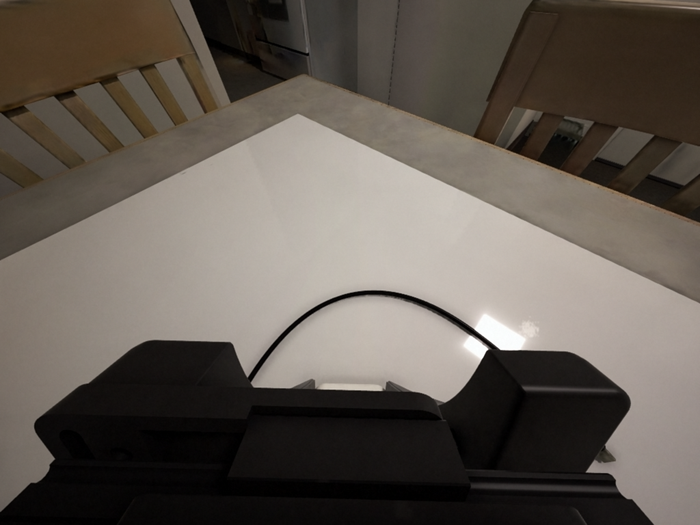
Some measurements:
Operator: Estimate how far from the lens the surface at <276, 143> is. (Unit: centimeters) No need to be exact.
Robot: 33 centimeters
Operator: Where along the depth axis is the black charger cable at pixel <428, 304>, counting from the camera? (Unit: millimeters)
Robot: 187 millimeters
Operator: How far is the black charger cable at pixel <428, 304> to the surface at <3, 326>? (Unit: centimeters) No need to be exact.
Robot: 35 centimeters
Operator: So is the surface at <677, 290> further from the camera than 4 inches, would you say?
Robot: yes
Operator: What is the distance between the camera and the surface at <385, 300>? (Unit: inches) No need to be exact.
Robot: 8 inches
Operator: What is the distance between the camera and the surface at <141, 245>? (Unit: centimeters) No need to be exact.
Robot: 23 centimeters
